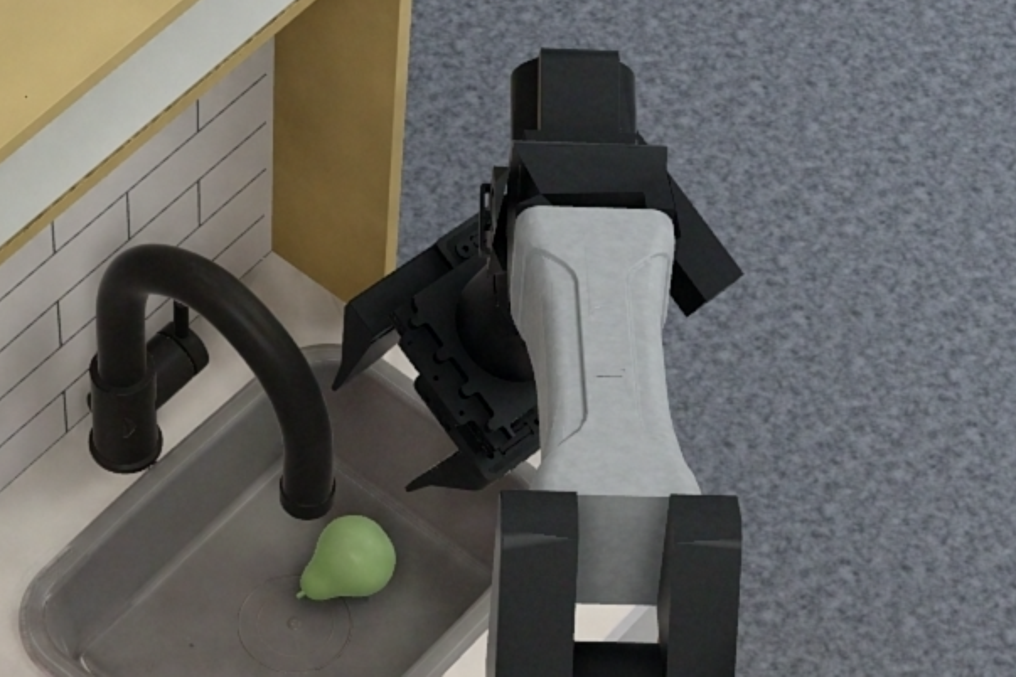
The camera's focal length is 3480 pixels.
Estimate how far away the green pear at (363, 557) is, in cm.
174.0
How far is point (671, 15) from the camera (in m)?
2.792
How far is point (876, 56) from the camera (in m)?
2.781
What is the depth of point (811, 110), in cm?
274.2
